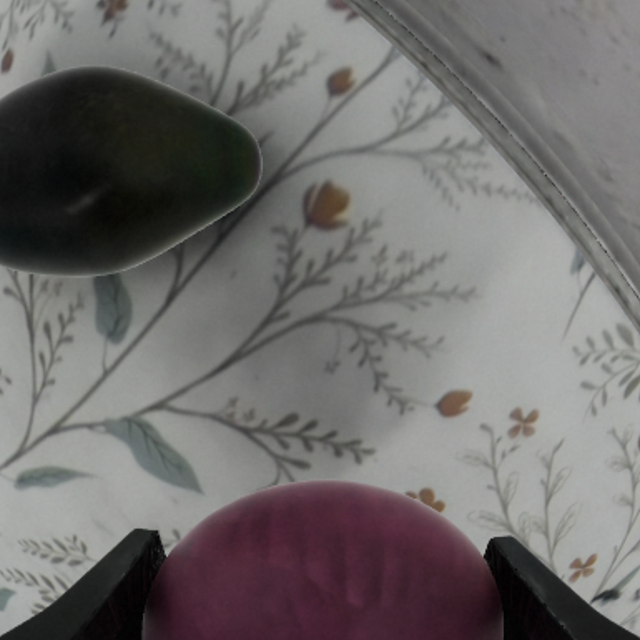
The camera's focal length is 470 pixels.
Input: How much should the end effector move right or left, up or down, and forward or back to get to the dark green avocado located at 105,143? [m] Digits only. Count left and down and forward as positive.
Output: (0.047, -0.086, 0.034)
